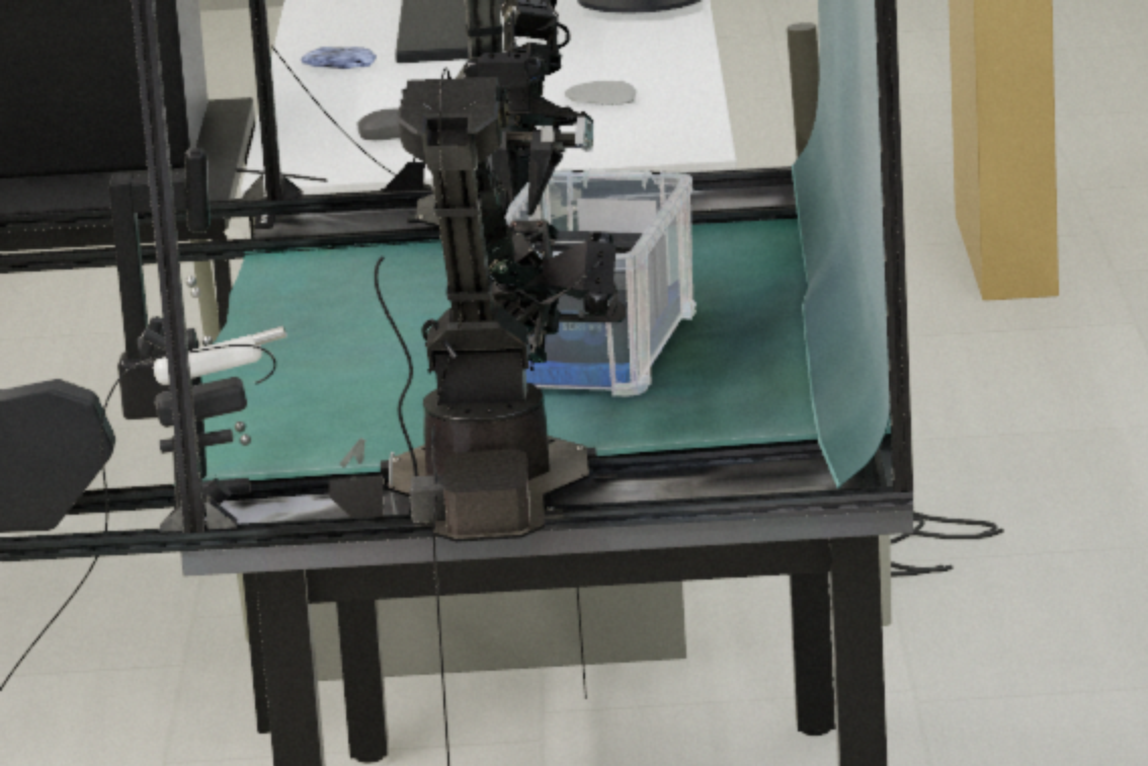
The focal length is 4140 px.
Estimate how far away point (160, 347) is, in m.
4.195
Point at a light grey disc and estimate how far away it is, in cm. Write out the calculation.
Pixel: (602, 94)
Edges: (565, 93), (635, 93)
Span in the image = 635 - 565 = 70 px
True span ~ 10.0 cm
Distance = focal length * true span / span in the image = 4140 * 10.0 / 70 = 591.4 cm
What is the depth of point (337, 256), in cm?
506.1
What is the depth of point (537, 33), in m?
4.703
